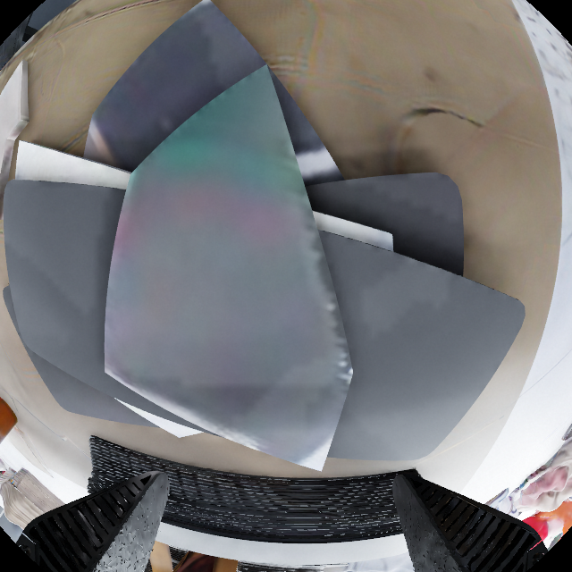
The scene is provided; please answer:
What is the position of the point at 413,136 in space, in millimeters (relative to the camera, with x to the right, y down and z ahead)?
(49, -58, 80)

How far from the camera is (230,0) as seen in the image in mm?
59

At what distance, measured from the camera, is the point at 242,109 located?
0.064 meters

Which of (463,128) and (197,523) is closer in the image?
(463,128)

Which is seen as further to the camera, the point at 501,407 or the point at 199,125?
the point at 501,407

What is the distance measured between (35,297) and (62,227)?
0.181ft

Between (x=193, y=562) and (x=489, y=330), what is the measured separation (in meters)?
0.388

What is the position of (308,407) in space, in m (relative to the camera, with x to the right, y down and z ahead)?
(0.010, 0.052, 0.102)

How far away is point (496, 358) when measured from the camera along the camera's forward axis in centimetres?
9.4

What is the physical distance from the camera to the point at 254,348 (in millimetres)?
92

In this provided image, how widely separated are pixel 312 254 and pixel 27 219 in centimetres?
14.4

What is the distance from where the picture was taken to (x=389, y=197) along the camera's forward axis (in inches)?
3.19

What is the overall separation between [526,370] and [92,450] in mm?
353

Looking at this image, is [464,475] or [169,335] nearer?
[169,335]

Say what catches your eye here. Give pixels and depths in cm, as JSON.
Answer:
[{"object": "iridescent sheet", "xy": [178, 295], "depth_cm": 8.7}]

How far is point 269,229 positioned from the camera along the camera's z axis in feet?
0.253

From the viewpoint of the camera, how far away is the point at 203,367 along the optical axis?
0.097 m

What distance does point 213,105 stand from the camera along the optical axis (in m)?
0.064
